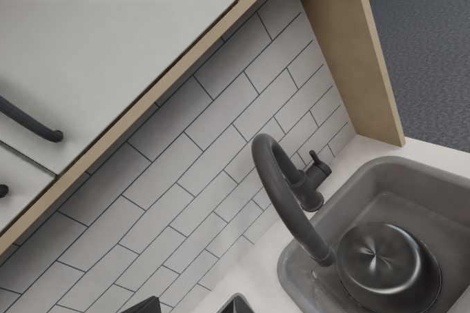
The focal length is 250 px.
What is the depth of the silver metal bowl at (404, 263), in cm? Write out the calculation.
True size ≈ 11.4 cm
Edges: (355, 303), (419, 239)
Size in the image = sqrt((419 - 355)^2 + (303 - 239)^2) = 91 px
Distance from the camera = focal length * true size / size in the image = 250 * 11.4 / 91 = 31.3 cm
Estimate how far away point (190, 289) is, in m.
0.382
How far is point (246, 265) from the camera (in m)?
0.394
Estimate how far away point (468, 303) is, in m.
0.227
